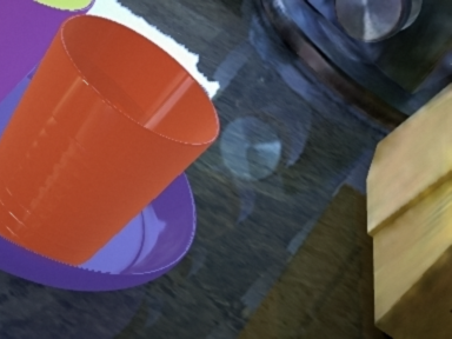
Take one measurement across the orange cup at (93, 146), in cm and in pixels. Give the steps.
Real size ≈ 6.7 cm
Edges: (17, 105), (166, 187)
Apparent size = √((166 − 17)² + (187 − 105)²) = 170 px
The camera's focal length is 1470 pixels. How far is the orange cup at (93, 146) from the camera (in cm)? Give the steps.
Depth = focal length × real size ÷ apparent size = 1470 × 6.7 ÷ 170 = 57.9 cm
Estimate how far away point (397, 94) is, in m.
0.963
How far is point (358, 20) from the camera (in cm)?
92.1
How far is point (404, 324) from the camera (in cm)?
72.9
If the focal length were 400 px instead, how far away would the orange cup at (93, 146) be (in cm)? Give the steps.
Depth = focal length × real size ÷ apparent size = 400 × 6.7 ÷ 170 = 15.8 cm
